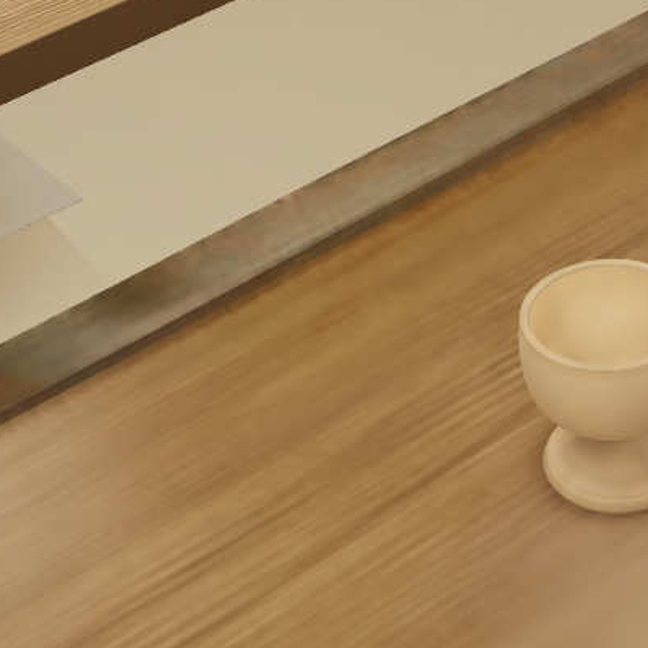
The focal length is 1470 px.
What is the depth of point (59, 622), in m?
0.425
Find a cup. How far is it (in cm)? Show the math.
Position in the image: (585, 328)
Edge pixels: (609, 259), (609, 513)
Apparent size = 513 - 259 = 254 px
Real size ≈ 7.2 cm
Depth = focal length * real size / apparent size = 1470 * 7.2 / 254 = 41.7 cm
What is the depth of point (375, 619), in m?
0.404
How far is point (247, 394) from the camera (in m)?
0.489
